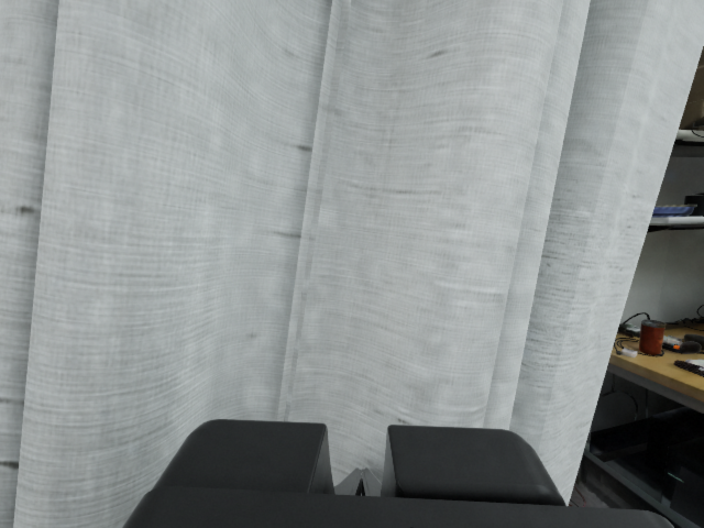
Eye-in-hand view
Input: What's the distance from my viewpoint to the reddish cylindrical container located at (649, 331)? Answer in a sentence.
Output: The depth is 1456 millimeters.
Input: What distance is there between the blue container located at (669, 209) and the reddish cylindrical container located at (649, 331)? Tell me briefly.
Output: About 565 millimeters.
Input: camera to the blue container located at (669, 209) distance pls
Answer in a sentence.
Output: It's 1269 millimeters away.
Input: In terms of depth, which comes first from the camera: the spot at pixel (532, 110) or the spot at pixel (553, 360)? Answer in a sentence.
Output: Pretty sure it's the spot at pixel (532, 110).
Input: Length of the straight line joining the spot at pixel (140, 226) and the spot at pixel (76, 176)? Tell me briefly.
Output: Looks like 17 millimeters.
